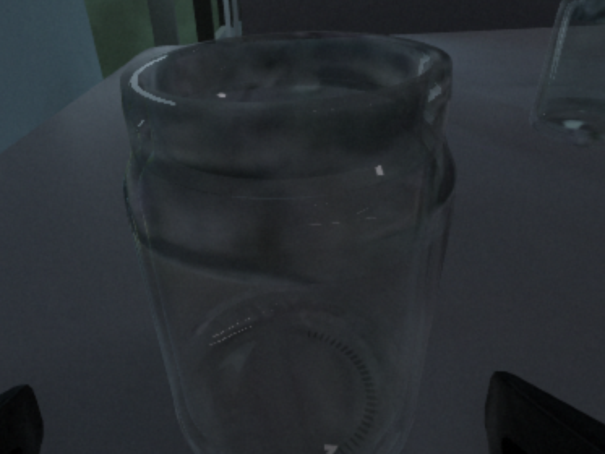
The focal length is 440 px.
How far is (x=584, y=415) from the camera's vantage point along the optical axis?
7.9cm

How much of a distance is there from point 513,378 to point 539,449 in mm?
16

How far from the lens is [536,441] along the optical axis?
0.080m

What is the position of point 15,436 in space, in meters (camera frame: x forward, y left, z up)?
(0.082, 0.056, -0.040)

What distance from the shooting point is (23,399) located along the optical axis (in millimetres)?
87

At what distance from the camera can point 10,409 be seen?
0.267 feet

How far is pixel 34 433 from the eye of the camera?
0.091 meters

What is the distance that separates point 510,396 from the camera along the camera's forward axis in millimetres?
88

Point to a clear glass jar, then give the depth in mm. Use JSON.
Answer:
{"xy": [291, 282], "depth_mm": 77}

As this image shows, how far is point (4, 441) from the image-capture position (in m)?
0.078

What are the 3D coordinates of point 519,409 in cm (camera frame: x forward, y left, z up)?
(8.5, -3.8, -3.3)

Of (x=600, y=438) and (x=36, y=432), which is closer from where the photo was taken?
(x=600, y=438)

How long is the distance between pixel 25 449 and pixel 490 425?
0.311 feet

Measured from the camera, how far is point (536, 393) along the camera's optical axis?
87mm
